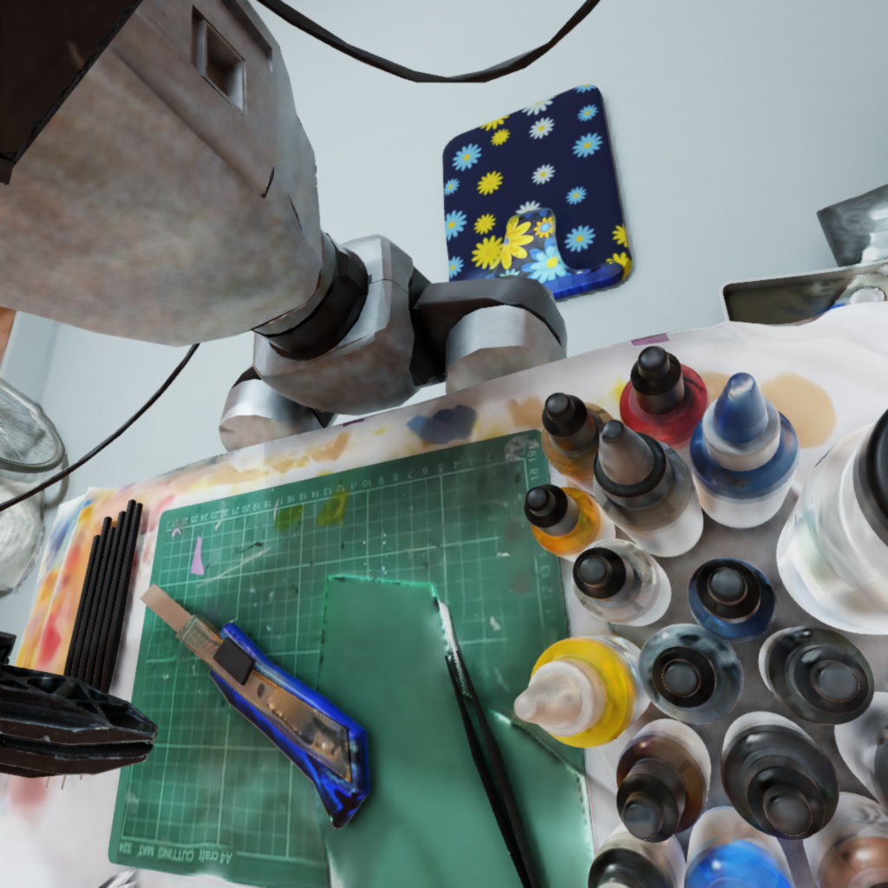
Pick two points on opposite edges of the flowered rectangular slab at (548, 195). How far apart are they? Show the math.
Actual span ≈ 41.6 cm
Edges: (444, 214), (619, 183)
Span in pixels = √((619 − 444)² + (214 − 183)²) = 178 px
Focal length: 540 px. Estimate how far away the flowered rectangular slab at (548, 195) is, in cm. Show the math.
Distance = focal length × actual span / span in pixels = 540 × 41.6 / 178 = 126.2 cm
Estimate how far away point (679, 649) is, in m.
0.16
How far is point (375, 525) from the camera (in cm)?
32.1
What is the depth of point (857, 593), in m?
0.13
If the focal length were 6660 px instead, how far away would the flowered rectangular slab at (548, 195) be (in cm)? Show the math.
Distance = focal length × actual span / span in pixels = 6660 × 41.6 / 178 = 1556.5 cm
